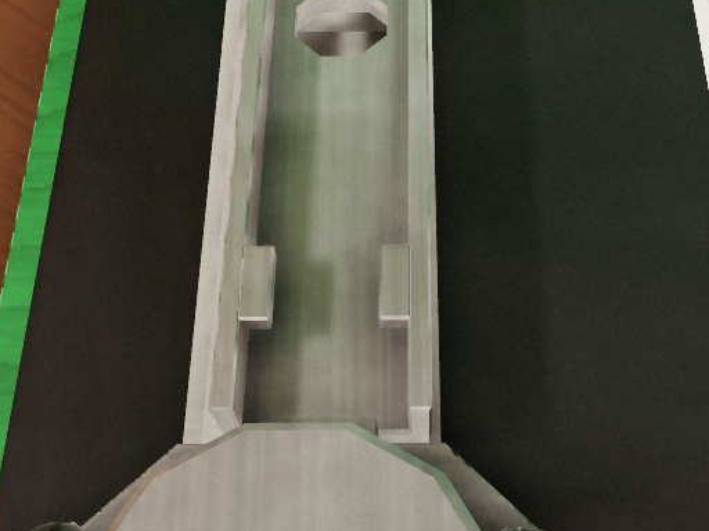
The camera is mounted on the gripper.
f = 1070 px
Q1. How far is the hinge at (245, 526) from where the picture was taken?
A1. about 8.0 centimeters

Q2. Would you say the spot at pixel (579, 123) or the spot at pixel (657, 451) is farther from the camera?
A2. the spot at pixel (579, 123)

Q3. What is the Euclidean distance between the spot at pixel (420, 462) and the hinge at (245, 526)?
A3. about 1.4 centimeters

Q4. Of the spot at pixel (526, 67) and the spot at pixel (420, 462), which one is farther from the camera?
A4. the spot at pixel (526, 67)

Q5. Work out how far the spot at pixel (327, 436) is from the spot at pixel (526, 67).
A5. about 7.4 centimeters

